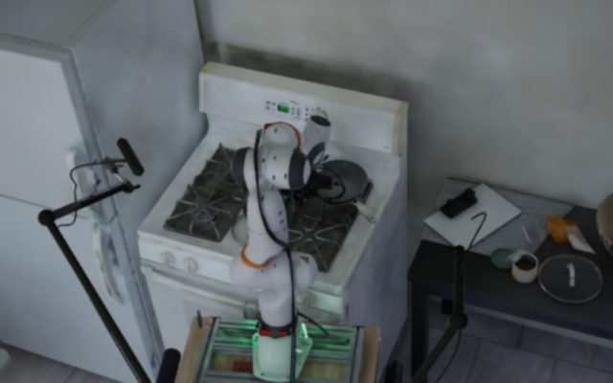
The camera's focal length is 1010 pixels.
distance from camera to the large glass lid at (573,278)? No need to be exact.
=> 11 feet
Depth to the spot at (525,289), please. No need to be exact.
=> 11 feet
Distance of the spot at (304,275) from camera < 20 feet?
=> yes
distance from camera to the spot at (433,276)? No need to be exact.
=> 11 feet
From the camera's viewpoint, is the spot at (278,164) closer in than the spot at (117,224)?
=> yes
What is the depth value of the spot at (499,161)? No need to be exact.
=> 12 feet
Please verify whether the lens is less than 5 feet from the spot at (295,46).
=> no
